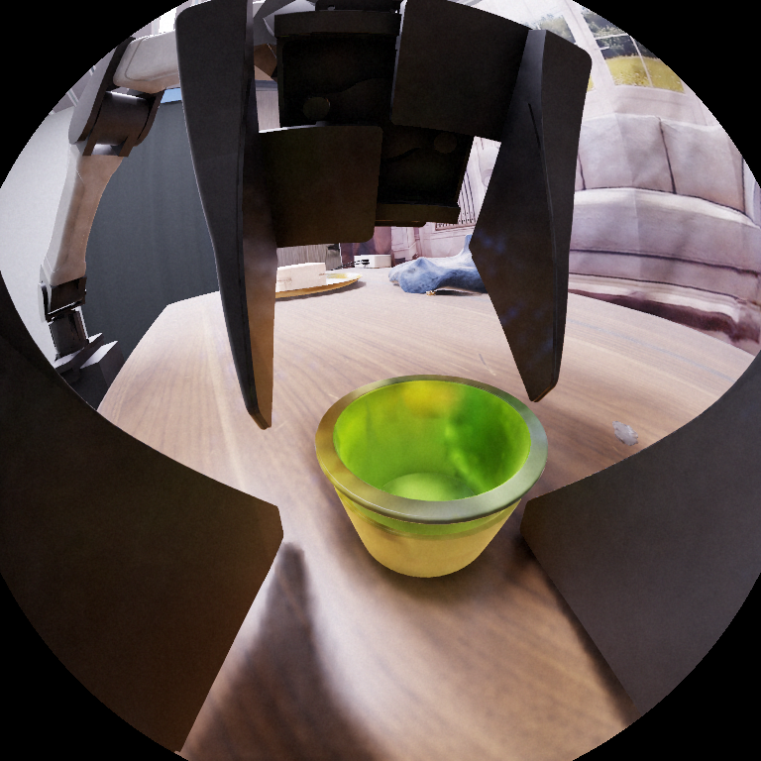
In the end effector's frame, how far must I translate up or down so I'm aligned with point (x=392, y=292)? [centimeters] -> Up 10.6 cm
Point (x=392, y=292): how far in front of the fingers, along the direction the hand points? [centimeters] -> 41.8 cm
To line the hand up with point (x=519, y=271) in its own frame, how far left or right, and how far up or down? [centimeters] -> Right 3.6 cm, then up 7.3 cm
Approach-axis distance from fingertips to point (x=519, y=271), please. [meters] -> 0.018 m
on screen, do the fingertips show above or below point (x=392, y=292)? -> Below
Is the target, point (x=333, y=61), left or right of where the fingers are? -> Left
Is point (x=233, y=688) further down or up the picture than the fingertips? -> Down
